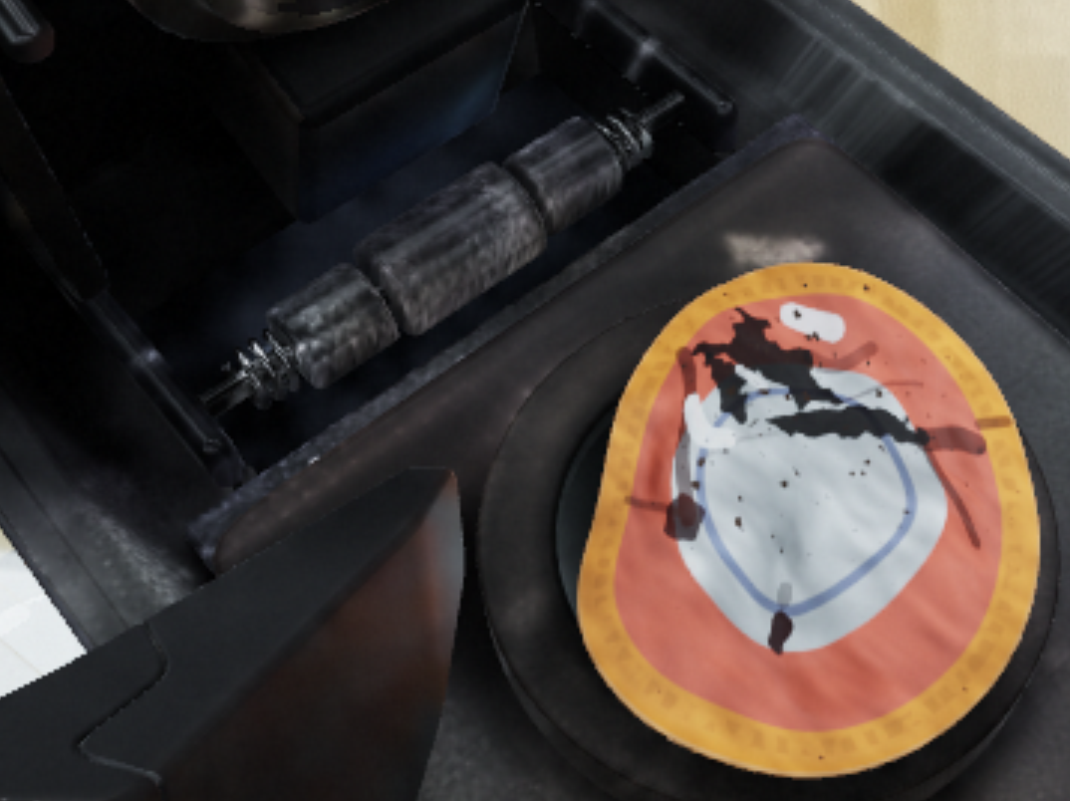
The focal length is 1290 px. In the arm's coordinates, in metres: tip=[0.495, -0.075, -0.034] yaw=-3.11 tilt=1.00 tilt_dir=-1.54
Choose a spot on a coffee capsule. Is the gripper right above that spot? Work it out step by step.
Coffee capsule: pixel (892, 494)
Going straight down, the gripper lands at: (784, 570)
Gap right in the image ≈ 0.011 m
Gap up in the image ≈ 0.009 m
Image right, in the arm's axes = (cos(yaw), sin(yaw)) = (cos(-3.11), sin(-3.11)) = (-1.000, -0.032)
Image up, in the arm's axes = (-sin(yaw), cos(yaw)) = (0.032, -1.000)
Move = gap right · image right + gap up · image up = 0.011 · (-1.000, -0.032) + 0.009 · (0.032, -1.000) = (-0.011, -0.009) m
Goal = tip + move = (0.495, -0.075) + (-0.011, -0.009) = (0.484, -0.084) m
Distance to move = √((-0.011)² + (-0.009)²) = 0.014 m
Lined up (within 0.02 m)? 0.014 < 0.02, so yes
